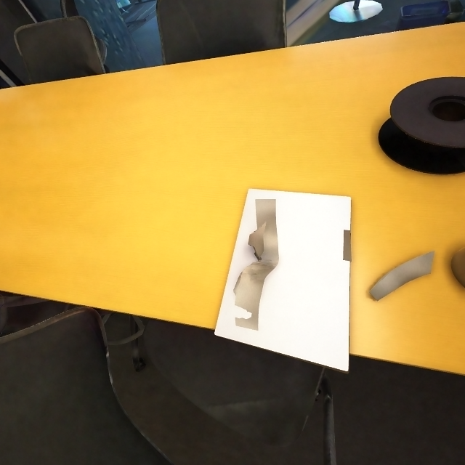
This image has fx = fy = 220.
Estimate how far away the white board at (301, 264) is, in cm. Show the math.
Physical span ~ 30.0 cm
Edge pixels: (281, 354), (318, 194)
Span in pixels = sqrt((318 - 281)**2 + (354 - 194)**2) = 164 px
Distance from the camera = focal length * physical span / span in pixels = 220 * 30.0 / 164 = 40.2 cm
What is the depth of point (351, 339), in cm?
32.4
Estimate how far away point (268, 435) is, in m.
0.467
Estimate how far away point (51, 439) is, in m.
0.267
